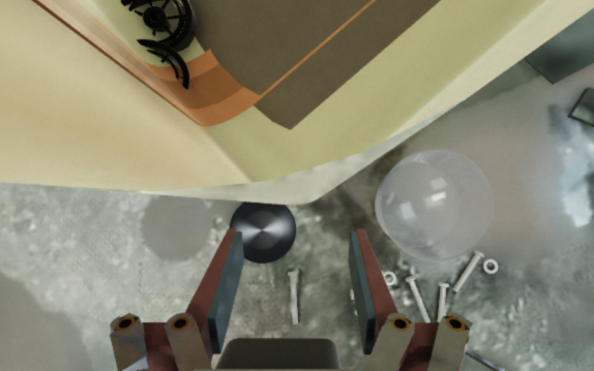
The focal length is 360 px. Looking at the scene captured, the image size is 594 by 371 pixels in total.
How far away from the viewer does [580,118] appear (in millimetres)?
247

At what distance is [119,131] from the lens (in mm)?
62

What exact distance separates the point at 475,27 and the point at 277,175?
0.177 meters

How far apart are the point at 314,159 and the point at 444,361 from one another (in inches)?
6.57

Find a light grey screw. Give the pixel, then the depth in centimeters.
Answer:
[413, 286], 24.3 centimeters

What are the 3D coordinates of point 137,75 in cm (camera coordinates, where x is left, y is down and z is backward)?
(6.1, -4.2, -14.0)

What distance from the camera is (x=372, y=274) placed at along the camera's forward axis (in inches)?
5.88

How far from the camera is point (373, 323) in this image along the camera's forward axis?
13.0 centimetres

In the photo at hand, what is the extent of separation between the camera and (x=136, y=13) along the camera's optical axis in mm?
254

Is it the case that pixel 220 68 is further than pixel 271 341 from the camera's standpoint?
Yes

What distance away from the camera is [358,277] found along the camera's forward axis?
0.151 metres

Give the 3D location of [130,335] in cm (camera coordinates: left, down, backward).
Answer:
(5.4, 4.8, -11.7)

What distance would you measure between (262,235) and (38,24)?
0.616ft

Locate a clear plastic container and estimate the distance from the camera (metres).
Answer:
(431,199), 0.250 metres

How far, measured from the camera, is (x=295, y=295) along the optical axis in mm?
246

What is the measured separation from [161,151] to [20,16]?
0.111ft

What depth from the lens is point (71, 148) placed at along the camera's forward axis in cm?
3.9

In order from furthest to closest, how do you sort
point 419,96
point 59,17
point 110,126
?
1. point 419,96
2. point 59,17
3. point 110,126

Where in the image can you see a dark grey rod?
[498,370]

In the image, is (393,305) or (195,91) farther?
(195,91)
